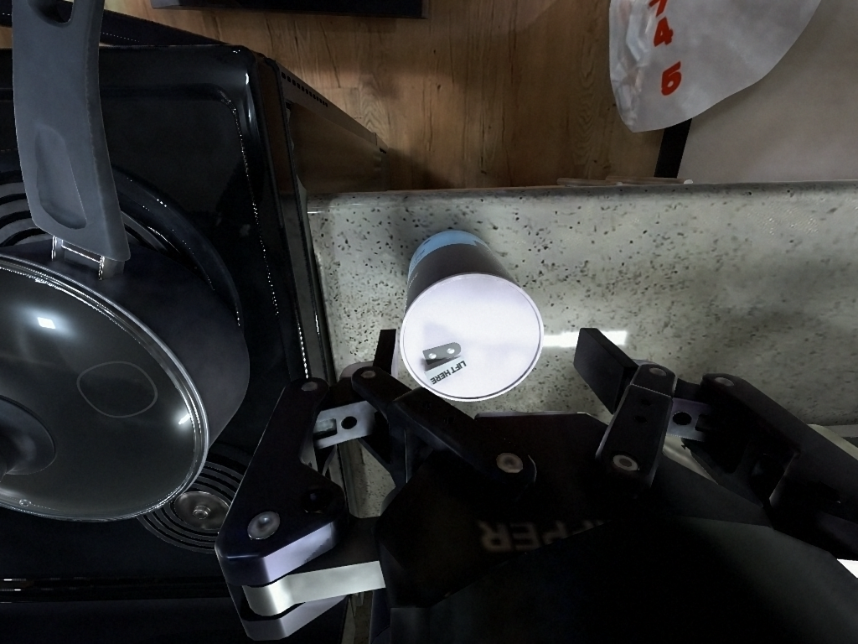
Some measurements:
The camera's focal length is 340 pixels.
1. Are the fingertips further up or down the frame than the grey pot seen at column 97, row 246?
Down
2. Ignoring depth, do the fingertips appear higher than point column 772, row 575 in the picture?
Yes
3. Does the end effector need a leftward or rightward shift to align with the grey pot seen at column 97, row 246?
Left
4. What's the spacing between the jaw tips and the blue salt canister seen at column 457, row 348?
About 0.035 metres
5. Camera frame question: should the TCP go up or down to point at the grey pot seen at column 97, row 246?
Up
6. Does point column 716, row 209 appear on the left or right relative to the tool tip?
Right
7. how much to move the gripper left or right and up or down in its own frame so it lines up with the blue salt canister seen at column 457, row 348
Left by 0.010 metres; down by 0.022 metres
